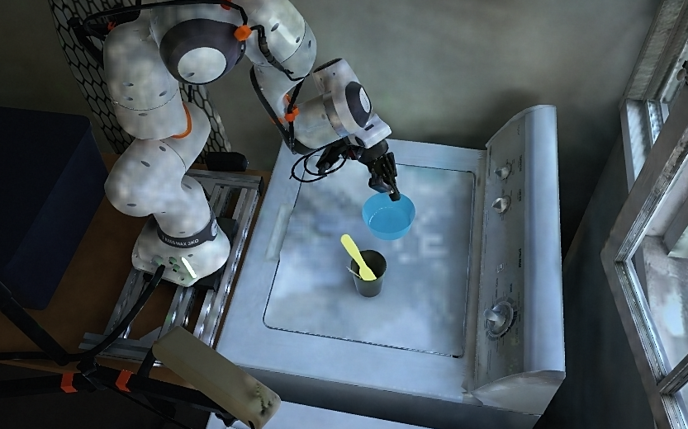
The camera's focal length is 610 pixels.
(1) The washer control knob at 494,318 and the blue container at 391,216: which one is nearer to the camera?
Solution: the washer control knob
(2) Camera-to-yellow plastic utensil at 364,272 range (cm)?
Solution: ~133 centimeters
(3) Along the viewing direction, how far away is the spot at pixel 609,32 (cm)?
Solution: ~134 centimeters
